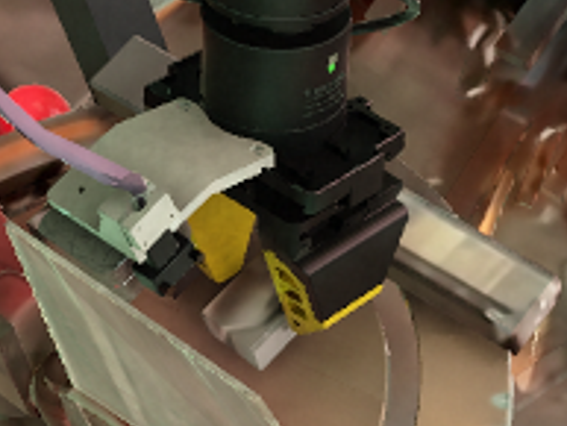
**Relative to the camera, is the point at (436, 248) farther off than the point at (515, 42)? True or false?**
False

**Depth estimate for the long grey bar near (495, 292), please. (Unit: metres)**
Approximately 0.789 m

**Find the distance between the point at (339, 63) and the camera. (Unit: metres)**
Approximately 0.729 m

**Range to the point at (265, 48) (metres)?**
Approximately 0.709 m

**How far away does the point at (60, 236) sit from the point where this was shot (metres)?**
Approximately 0.726 m

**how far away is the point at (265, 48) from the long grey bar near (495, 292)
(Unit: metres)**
Approximately 0.155 m

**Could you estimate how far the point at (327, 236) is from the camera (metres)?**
Approximately 0.750 m

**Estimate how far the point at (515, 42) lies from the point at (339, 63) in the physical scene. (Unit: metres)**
Approximately 0.949 m

